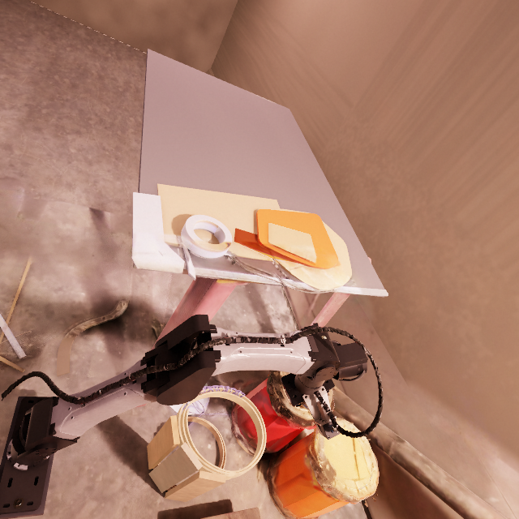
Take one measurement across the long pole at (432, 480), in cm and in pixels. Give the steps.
Physical span ≈ 5.6 cm
Opposite edges: (427, 488), (441, 469)
Span in pixels = √((441 - 427)² + (488 - 469)²) = 24 px
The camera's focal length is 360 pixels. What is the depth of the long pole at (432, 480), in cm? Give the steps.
Distance = focal length · physical span / span in pixels = 360 · 5.6 / 24 = 84.0 cm
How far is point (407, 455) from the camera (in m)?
0.911
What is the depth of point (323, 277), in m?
0.745
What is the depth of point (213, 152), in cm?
90.8
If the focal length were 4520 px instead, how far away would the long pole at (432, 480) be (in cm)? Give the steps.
Distance = focal length · physical span / span in pixels = 4520 · 5.6 / 24 = 1054.7 cm
